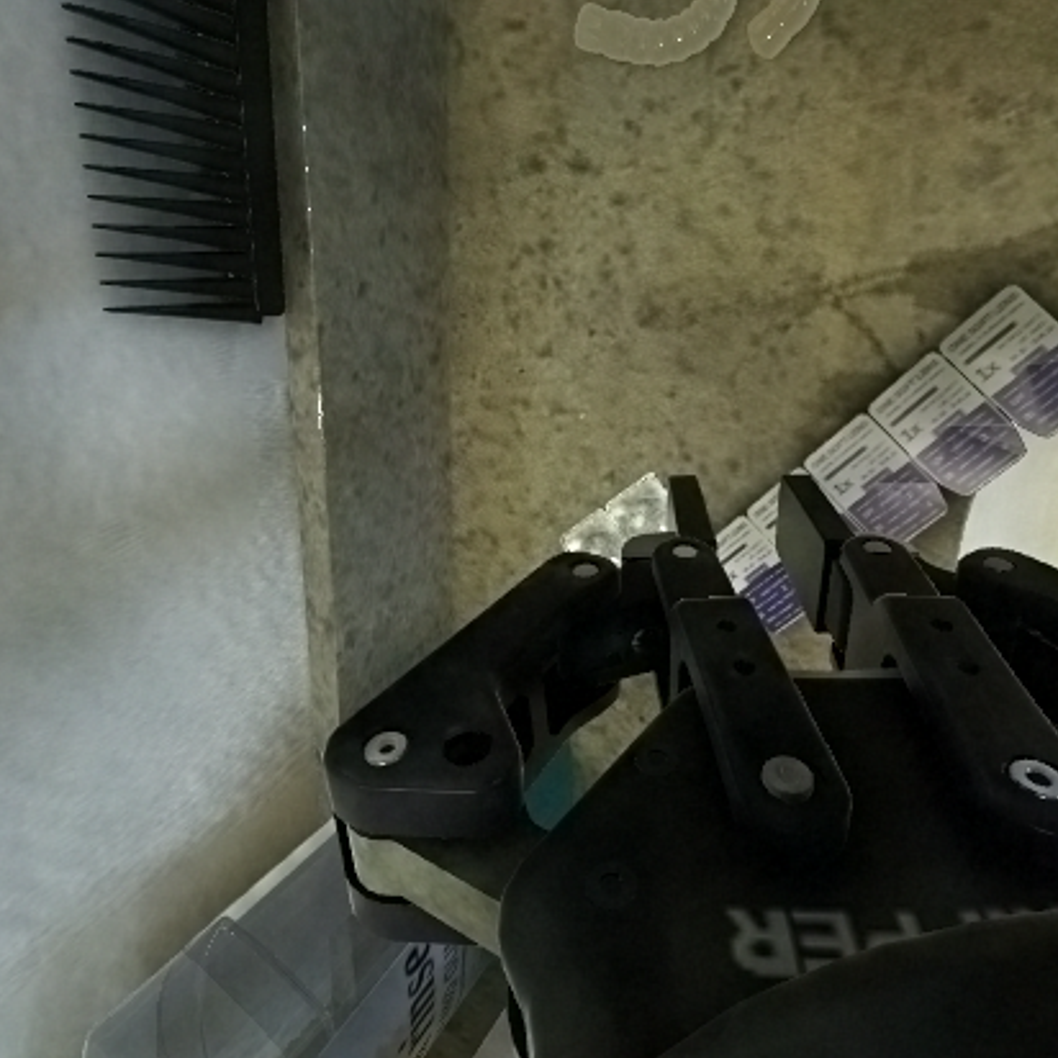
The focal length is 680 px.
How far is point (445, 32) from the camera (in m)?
0.291
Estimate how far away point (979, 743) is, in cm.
7.5
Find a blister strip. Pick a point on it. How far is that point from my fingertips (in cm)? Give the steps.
Where the fingertips would meet: at (736, 513), depth ≈ 17.1 cm
Blister strip: at (864, 473), depth ≈ 23.9 cm
Forward = object depth − fingertip depth = 23.9 − 17.1 = 6.8 cm
Right of the fingertips ≈ 6.0 cm
Down from the fingertips ≈ -0.7 cm
Distance = √(forward² + right² + down²) = √(6.8² + 6.0² + (-0.7)²) = 9.1 cm
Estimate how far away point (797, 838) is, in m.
0.066
